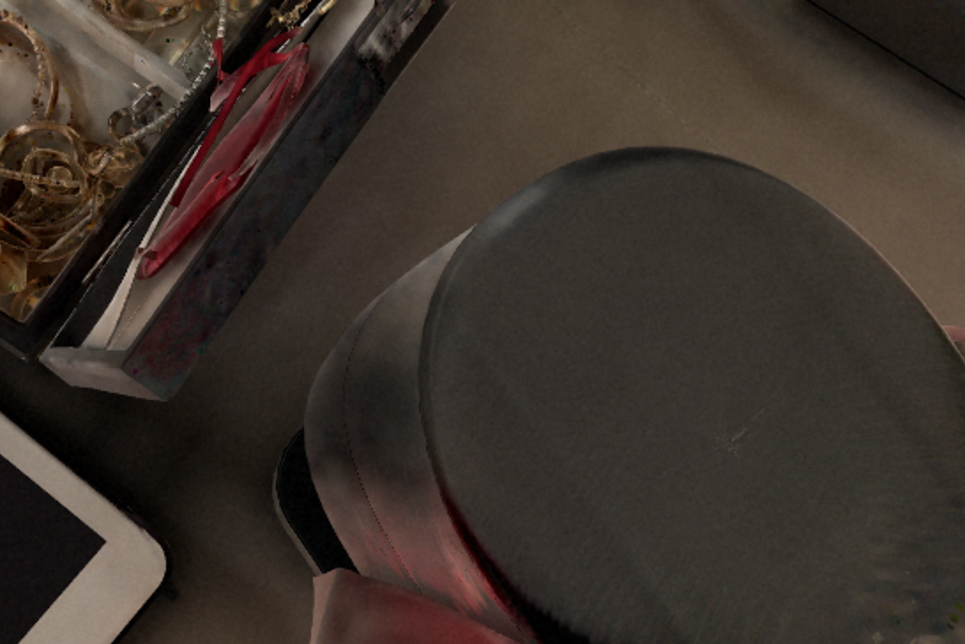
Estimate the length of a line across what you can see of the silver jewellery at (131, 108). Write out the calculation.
Actual size: about 2.1 cm
Edges: (108, 124), (162, 89)
Size in the image = sqrt((162 - 108)^2 + (124 - 89)^2) = 64 px
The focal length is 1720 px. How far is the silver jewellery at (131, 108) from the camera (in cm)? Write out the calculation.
Distance from the camera = focal length * actual size / size in the image = 1720 * 2.1 / 64 = 56.4 cm
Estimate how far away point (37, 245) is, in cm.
52.8
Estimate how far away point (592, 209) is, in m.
0.276
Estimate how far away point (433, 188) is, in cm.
57.2
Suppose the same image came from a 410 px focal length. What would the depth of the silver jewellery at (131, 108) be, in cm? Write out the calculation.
Distance from the camera = focal length * actual size / size in the image = 410 * 2.1 / 64 = 13.5 cm
